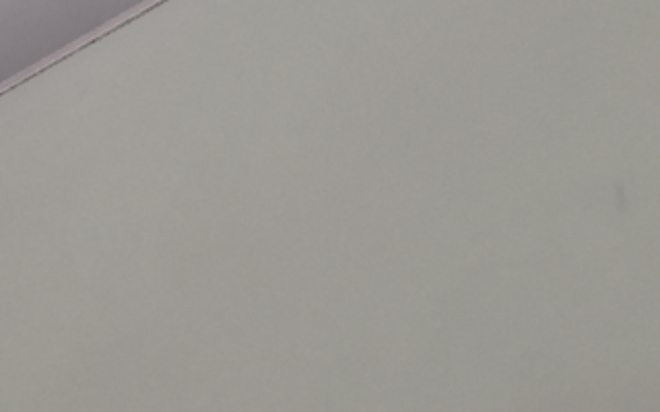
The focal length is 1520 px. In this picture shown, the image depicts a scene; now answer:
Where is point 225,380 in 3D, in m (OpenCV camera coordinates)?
(-0.023, 0.038, 0.331)

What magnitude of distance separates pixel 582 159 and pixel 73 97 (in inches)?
7.31

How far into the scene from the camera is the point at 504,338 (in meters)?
0.303

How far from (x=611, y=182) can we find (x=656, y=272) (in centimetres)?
3.2

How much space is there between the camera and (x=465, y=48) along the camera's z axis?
0.387m

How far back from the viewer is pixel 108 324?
36.5cm

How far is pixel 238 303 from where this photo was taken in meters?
0.349

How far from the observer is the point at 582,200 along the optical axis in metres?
0.324

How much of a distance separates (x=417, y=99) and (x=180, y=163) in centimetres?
6.9

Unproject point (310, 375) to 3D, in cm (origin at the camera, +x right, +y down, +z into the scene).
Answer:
(-0.4, 3.6, 32.0)

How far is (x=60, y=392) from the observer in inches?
13.91

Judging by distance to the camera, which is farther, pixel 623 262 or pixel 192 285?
pixel 192 285

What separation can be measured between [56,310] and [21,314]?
0.011 m

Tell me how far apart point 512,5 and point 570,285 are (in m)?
0.110

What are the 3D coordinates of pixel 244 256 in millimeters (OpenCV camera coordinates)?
(-20, 12, 362)

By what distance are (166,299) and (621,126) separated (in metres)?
0.114

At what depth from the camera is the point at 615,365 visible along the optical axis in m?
0.285

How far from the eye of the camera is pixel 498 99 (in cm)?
36.4

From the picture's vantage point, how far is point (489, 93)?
36.8cm
